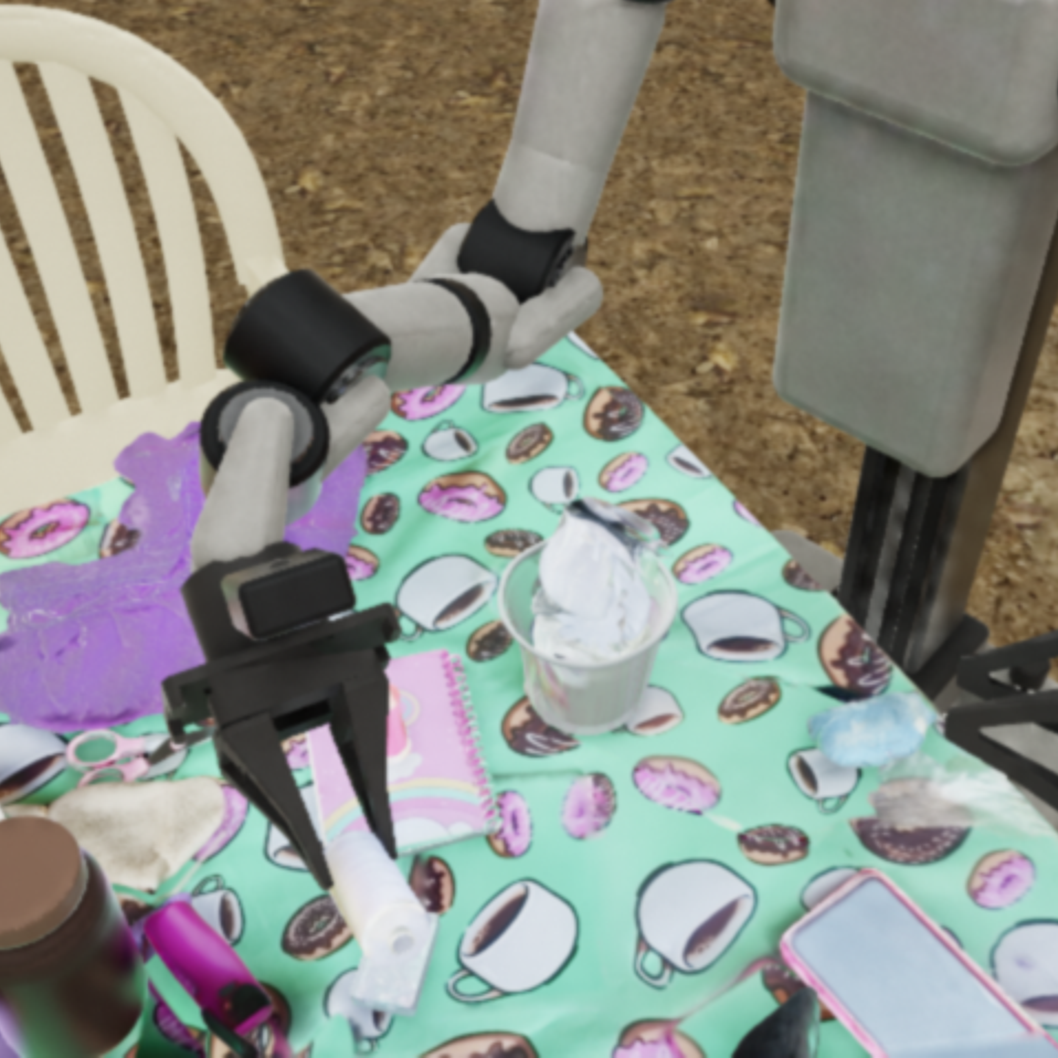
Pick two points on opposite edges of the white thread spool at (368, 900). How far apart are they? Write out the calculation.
True size ≈ 2.9 cm
Edge pixels: (342, 916), (404, 879)
Size in pixels = √((404 - 342)² + (916 - 879)²) = 72 px
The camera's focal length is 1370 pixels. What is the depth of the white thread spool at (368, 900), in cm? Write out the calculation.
Depth = focal length · true size / size in pixels = 1370 · 2.9 / 72 = 55.2 cm
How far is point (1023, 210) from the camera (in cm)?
86.4
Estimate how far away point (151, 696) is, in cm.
90.7
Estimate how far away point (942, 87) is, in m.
0.80
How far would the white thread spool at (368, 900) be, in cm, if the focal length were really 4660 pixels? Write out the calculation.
Depth = focal length · true size / size in pixels = 4660 · 2.9 / 72 = 187.7 cm
